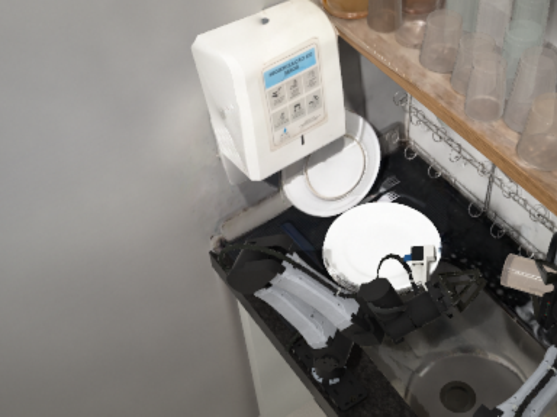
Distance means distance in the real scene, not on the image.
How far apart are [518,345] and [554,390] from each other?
678mm

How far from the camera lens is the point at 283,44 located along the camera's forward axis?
5.426ft

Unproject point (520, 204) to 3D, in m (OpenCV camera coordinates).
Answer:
(0.567, -0.009, 1.927)

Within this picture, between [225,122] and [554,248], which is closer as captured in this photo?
[554,248]

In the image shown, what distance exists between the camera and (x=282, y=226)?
6.909 ft

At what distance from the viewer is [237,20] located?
169.2 cm

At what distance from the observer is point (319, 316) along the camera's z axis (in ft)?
5.473

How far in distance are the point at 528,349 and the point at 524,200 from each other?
1.125 ft

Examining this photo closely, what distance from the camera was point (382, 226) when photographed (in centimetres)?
203.3

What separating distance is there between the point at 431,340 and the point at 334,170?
0.487 metres

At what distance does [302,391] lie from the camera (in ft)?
8.869

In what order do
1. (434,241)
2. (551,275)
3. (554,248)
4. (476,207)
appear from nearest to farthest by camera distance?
(551,275)
(554,248)
(434,241)
(476,207)

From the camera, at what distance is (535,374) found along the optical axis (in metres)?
1.262

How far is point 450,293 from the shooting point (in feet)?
4.877

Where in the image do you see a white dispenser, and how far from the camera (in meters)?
(279, 52), 1.646 meters

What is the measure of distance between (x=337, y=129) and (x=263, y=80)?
281 mm

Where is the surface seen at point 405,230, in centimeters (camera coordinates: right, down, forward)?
(31.0, 5.5, 201.6)

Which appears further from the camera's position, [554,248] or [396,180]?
[396,180]
